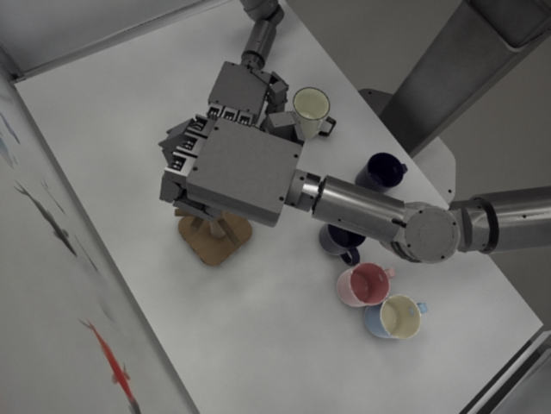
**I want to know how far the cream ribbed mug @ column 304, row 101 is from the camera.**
839mm.

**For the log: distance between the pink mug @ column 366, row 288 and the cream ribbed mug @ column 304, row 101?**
441mm.

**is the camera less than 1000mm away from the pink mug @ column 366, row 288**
Yes.

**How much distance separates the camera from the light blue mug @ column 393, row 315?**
761mm.

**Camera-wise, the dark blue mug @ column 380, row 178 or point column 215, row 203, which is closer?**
Point column 215, row 203.

